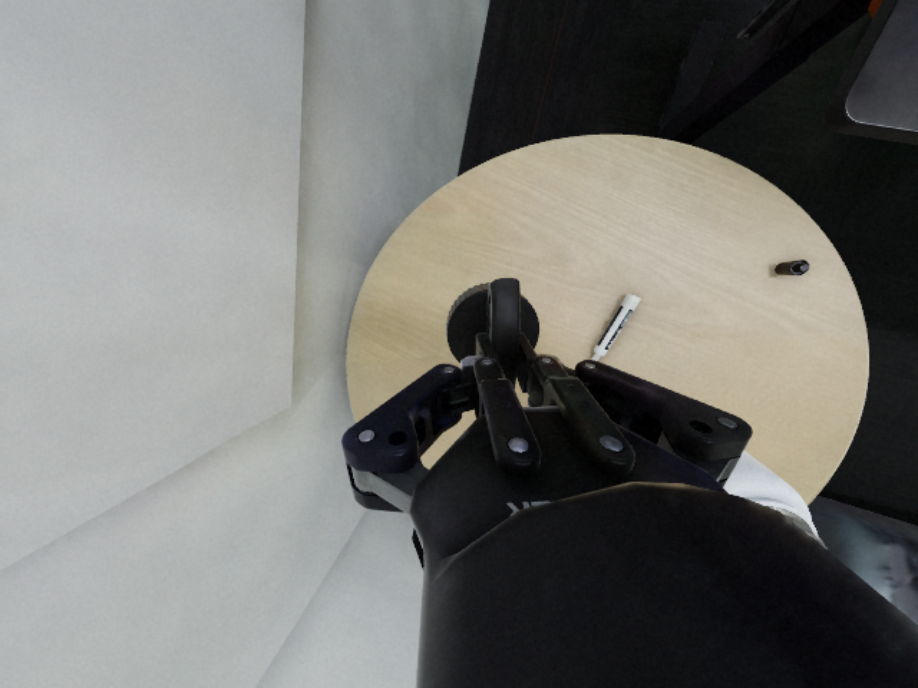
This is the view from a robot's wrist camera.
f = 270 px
### Does aligning the hand with the white marker near (617, 323) involve moving right?
yes

### How much more must the gripper move forward for its fingers to be level with the white marker near (617, 323)? [mm]
193 mm

